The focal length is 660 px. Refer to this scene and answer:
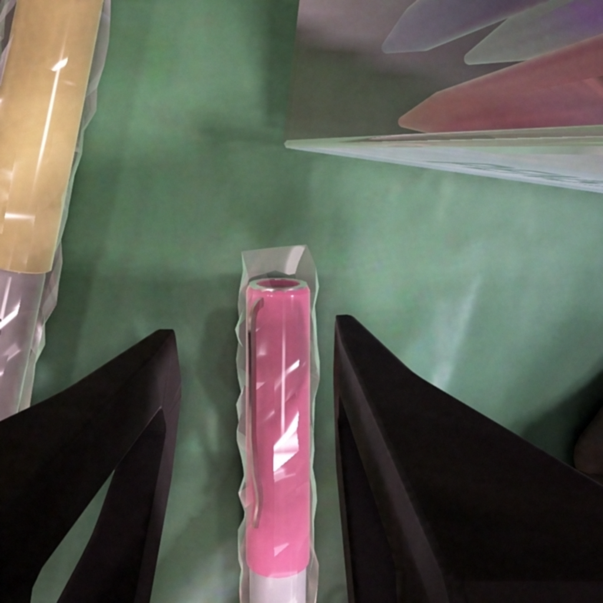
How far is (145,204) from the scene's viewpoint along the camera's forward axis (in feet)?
0.395

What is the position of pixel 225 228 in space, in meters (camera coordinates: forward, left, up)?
(0.125, 0.014, 0.014)

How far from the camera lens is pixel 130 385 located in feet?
0.287

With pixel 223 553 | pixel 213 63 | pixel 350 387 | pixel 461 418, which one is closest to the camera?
pixel 461 418

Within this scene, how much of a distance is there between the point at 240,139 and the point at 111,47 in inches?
1.06

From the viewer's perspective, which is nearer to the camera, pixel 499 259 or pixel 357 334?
pixel 357 334

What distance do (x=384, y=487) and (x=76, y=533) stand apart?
9.1 cm

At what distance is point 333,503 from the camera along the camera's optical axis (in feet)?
0.475

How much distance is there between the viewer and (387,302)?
138mm

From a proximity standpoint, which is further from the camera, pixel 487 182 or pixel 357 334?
pixel 487 182

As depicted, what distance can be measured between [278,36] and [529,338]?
0.277ft

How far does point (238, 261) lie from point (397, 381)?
2.28 inches

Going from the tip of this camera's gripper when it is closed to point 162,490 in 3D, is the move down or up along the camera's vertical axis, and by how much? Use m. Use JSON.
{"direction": "down", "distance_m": 0.021}

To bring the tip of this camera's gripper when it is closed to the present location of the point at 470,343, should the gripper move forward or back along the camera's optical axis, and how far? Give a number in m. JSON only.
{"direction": "forward", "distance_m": 0.027}

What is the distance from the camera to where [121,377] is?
0.287 feet

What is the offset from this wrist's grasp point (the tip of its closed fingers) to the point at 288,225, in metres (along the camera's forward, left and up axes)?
(0.011, -0.006, 0.024)

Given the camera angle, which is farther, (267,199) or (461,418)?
(267,199)

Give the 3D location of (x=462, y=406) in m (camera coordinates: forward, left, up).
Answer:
(0.069, -0.017, -0.011)

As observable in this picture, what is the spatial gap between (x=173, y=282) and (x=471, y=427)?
75 mm

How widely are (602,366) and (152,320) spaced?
0.105 metres

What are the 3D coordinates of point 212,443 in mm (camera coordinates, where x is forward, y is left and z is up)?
(134, 18, -29)

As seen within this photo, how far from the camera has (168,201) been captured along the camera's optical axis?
0.399 feet

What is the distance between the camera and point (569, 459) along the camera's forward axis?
6.28 inches

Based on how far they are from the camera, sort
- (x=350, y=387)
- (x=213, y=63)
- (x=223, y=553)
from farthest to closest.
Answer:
(x=223, y=553) > (x=213, y=63) > (x=350, y=387)

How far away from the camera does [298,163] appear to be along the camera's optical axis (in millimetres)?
126

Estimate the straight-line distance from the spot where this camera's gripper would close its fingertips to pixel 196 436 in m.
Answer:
0.027

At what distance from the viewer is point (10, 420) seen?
7.3 centimetres
